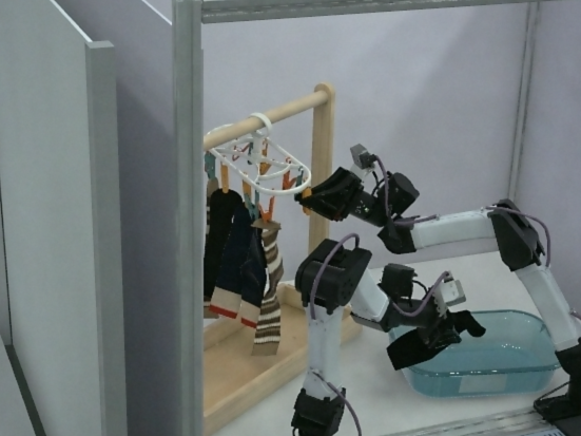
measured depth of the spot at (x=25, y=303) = 2.41 m
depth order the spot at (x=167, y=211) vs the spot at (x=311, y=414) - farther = The spot at (x=311, y=414)
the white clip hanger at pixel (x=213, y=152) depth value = 2.41 m
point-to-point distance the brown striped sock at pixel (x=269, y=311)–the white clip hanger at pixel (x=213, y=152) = 0.36 m
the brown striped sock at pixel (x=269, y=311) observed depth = 2.38 m
